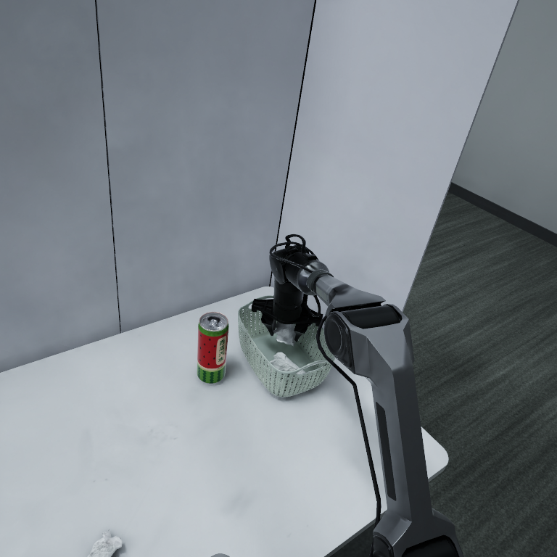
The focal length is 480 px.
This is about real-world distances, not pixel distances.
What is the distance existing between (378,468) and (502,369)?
160.2 cm

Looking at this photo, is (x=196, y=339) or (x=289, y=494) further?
(x=196, y=339)

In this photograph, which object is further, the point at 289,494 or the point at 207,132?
the point at 207,132

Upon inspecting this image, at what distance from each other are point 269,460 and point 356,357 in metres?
0.348

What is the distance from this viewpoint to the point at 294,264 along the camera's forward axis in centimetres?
73.8

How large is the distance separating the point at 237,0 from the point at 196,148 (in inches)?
10.11

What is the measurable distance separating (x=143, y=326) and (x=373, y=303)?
1.948 ft

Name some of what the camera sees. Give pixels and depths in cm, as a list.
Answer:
- red soda can (215, 347): 88.7 cm
- white waste paper (108, 547): 66.0 cm

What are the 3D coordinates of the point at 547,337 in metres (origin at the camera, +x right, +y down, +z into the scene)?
(1.368, 0.301, 2.423)

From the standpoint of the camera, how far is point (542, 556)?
1.509 metres

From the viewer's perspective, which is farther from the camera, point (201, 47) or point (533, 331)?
point (533, 331)

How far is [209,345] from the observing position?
0.882 meters

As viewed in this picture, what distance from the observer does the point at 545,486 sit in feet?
5.636

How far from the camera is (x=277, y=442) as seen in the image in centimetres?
85.9

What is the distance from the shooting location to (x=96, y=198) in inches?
32.86

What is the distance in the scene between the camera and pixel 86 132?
2.504 ft

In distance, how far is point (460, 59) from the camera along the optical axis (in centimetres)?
68.0

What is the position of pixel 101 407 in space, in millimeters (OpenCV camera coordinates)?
(-326, 238, 874)
